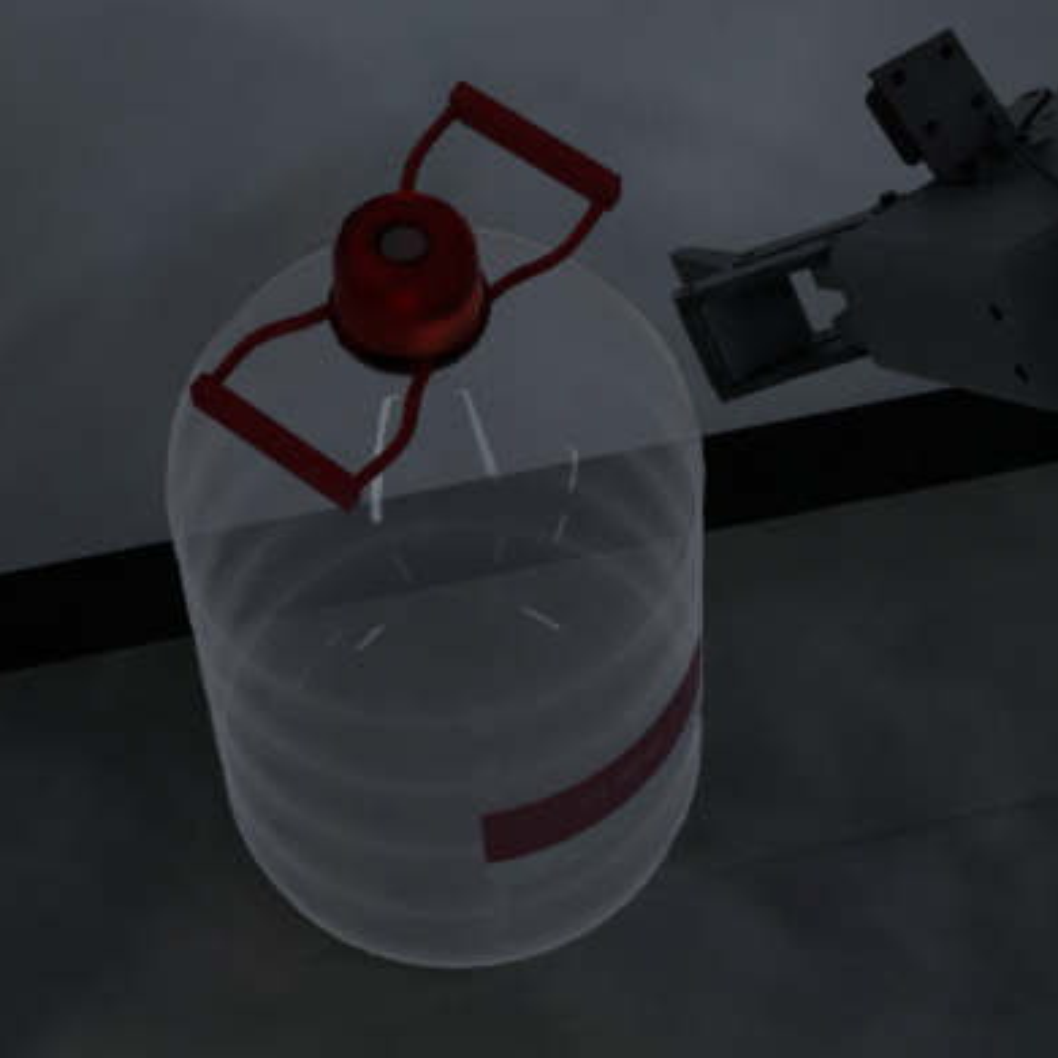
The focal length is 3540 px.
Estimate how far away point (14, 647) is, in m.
2.08
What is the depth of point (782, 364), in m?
0.98
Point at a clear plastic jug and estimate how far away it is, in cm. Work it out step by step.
Pixel: (500, 769)
Edges: (181, 587), (704, 474)
Size in the image = sqrt((704 - 181)^2 + (587 - 474)^2) = 535 px
Real size ≈ 26.4 cm
Depth = focal length * real size / size in the image = 3540 * 26.4 / 535 = 174.7 cm
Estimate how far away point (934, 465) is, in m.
2.17
